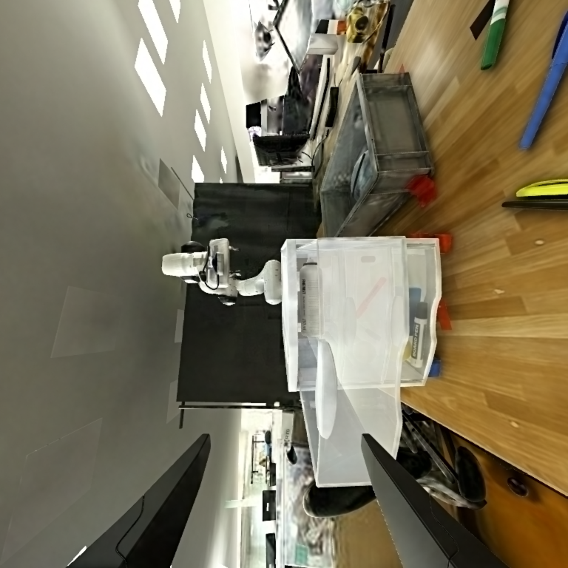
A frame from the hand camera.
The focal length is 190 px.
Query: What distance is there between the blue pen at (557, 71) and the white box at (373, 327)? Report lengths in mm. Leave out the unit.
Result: 356
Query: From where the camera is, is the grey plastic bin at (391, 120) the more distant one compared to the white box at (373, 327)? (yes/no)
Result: Yes.
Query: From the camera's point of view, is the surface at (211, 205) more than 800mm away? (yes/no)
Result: Yes.
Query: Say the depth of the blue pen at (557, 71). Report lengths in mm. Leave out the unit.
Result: 205
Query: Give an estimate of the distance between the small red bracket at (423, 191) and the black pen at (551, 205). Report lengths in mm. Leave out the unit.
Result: 220
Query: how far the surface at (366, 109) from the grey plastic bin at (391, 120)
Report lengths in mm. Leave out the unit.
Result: 63
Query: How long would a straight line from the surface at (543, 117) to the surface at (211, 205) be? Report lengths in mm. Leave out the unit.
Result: 1685
